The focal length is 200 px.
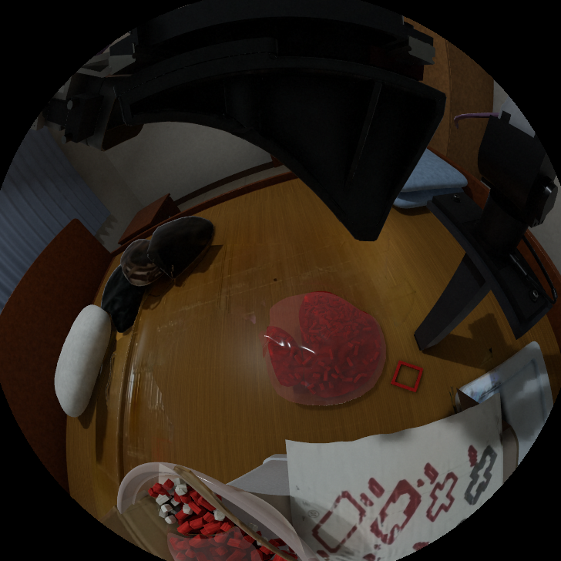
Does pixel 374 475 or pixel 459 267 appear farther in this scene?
pixel 459 267

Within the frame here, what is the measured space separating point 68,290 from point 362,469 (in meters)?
1.743

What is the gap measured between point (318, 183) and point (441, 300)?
361mm

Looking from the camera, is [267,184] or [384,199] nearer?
[384,199]

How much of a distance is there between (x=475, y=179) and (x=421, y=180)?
340mm

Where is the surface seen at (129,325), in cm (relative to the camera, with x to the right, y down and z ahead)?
(-64.6, 18.8, 69.7)

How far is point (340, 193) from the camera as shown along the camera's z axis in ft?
0.256

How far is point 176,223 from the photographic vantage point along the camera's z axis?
3.368ft

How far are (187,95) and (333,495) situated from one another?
0.252 m

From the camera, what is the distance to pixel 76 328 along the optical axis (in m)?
0.627

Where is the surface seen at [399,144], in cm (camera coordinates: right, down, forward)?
(4.6, -5.3, 5.8)

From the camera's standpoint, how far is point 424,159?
634mm

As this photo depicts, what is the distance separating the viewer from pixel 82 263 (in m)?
1.042

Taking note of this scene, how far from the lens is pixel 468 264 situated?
0.659ft

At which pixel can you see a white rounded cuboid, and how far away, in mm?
(72, 386), 482 mm

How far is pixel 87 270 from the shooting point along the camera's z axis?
42.60 inches

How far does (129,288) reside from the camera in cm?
82.4

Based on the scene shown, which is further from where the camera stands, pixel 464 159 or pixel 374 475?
pixel 464 159
